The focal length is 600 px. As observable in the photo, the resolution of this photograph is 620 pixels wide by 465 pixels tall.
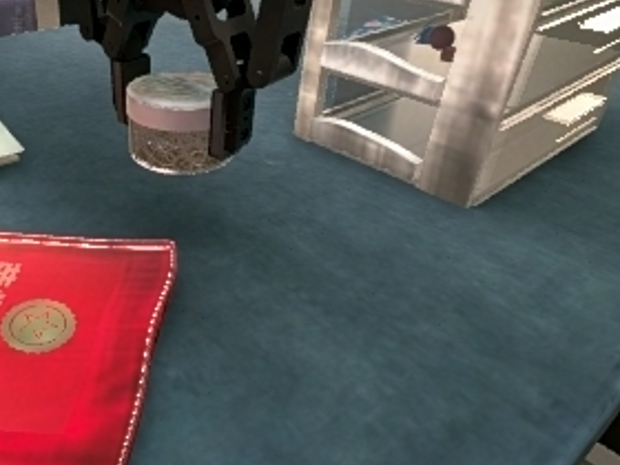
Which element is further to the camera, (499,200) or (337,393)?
(499,200)

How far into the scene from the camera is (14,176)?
390 millimetres

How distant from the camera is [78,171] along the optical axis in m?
0.406

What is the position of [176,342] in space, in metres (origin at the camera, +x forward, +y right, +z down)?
(0.281, -0.066, 0.052)

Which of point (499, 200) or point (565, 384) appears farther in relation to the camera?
point (499, 200)

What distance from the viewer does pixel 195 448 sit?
23.6cm

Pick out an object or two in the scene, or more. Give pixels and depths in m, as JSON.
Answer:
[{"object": "organizer", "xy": [494, 89], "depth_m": 0.380}]

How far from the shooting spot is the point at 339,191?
0.424m

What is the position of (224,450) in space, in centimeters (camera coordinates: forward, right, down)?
(23.7, -3.5, 8.4)

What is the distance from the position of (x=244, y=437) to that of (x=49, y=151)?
28.9cm

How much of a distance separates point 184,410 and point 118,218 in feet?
0.513

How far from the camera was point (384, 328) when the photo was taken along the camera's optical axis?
0.311 metres

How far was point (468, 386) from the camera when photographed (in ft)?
0.944

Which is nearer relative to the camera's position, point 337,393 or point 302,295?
point 337,393

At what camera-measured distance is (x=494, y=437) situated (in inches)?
10.49

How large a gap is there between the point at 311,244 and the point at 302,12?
14.9 cm

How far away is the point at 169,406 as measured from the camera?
0.819 feet

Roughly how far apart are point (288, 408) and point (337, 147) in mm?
254
